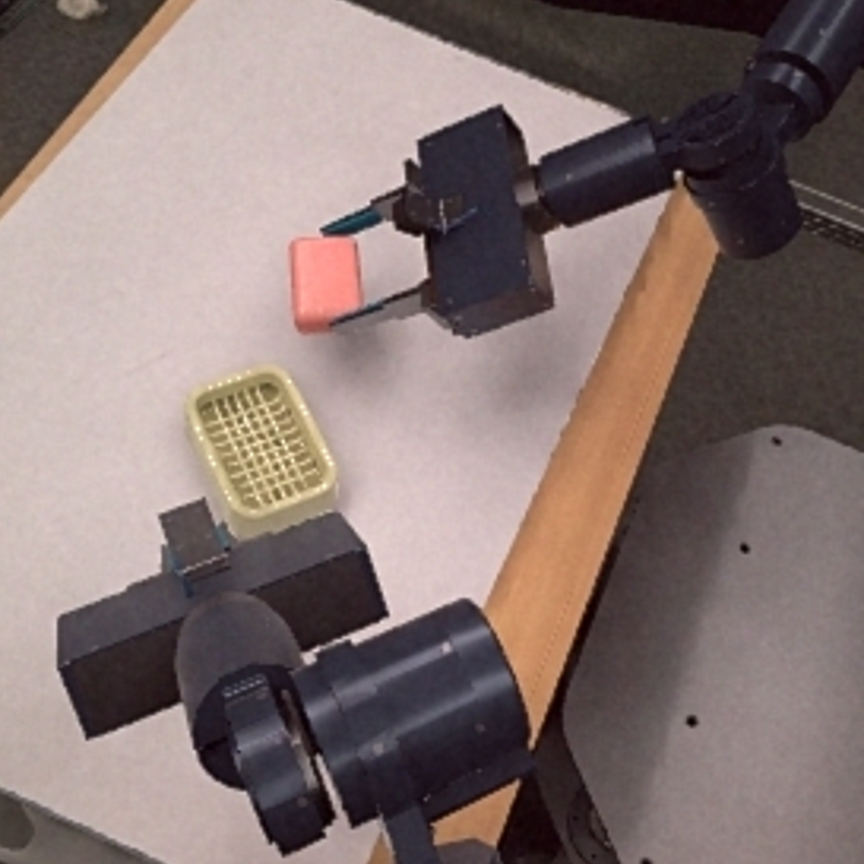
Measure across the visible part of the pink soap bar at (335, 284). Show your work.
Real size ≈ 5.3 cm
Opposite edges: (291, 287), (360, 283)
Apparent size = √((360 - 291)² + (287 - 283)²) = 69 px
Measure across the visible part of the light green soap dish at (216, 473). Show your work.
Real size ≈ 9.0 cm
Opposite edges: (206, 475), (316, 424)
Apparent size = √((316 - 206)² + (475 - 424)²) = 121 px
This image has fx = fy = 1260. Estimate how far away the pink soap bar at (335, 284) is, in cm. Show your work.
Depth = focal length · real size / apparent size = 1260 · 5.3 / 69 = 96.8 cm
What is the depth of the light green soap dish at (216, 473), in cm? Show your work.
Depth = focal length · real size / apparent size = 1260 · 9.0 / 121 = 93.7 cm
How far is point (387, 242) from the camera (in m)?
1.108
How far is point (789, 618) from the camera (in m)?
1.236
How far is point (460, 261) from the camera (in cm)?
90.4
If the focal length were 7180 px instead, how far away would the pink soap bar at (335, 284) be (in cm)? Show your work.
Depth = focal length · real size / apparent size = 7180 · 5.3 / 69 = 551.5 cm
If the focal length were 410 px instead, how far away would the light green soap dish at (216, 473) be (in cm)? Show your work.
Depth = focal length · real size / apparent size = 410 · 9.0 / 121 = 30.5 cm
